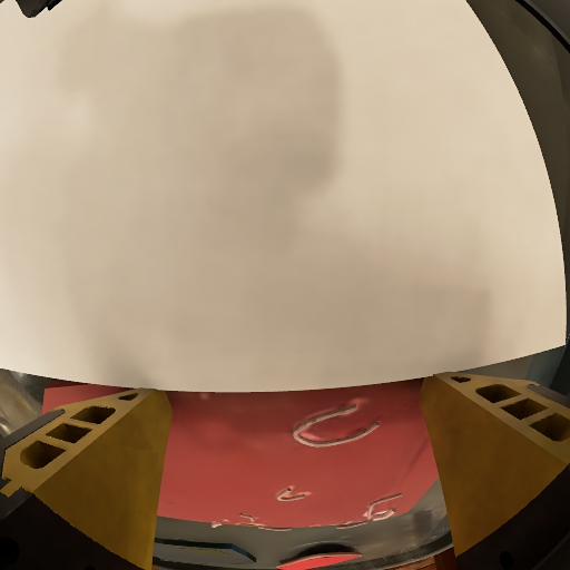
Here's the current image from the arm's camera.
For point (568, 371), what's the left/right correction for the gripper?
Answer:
0.169 meters to the right
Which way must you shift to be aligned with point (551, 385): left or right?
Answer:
right
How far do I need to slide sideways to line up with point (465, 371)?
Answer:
0.074 meters to the right
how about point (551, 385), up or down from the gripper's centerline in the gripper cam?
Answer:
down
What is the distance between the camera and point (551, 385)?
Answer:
0.125 meters
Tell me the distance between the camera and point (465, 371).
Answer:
0.105 meters
